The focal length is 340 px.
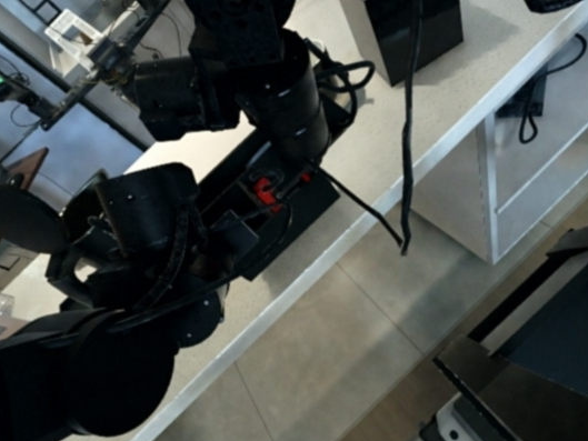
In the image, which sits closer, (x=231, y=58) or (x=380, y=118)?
(x=231, y=58)

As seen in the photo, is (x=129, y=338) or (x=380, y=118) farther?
(x=380, y=118)

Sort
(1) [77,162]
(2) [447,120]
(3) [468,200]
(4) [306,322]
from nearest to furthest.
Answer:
(2) [447,120]
(3) [468,200]
(4) [306,322]
(1) [77,162]

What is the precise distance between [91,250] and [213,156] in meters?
0.325

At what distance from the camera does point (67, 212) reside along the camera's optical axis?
1.691 ft

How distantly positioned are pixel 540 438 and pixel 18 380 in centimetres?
18.2

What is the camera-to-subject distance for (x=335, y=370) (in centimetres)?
122.8

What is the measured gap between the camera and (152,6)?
1504mm

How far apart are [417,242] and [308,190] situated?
3.360 ft

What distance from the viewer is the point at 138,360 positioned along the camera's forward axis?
0.178m

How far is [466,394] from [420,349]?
1068 millimetres

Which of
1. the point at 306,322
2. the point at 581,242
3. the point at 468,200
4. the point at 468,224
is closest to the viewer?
the point at 581,242

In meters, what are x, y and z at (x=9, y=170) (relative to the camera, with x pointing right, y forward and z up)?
(-1.239, 1.493, 0.219)

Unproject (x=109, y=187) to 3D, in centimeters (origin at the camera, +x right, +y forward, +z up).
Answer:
(-11.7, 21.7, 2.1)

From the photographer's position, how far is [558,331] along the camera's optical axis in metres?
0.162

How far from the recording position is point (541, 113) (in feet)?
2.643

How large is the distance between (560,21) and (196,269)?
593mm

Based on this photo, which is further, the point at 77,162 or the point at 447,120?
the point at 77,162

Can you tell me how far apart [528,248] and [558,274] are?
1.161 m

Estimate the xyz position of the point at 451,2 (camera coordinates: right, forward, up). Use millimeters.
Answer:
(230, 479, 317)

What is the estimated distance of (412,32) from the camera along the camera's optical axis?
0.520ft

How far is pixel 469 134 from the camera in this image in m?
0.594

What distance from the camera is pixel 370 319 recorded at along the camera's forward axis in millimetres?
1251
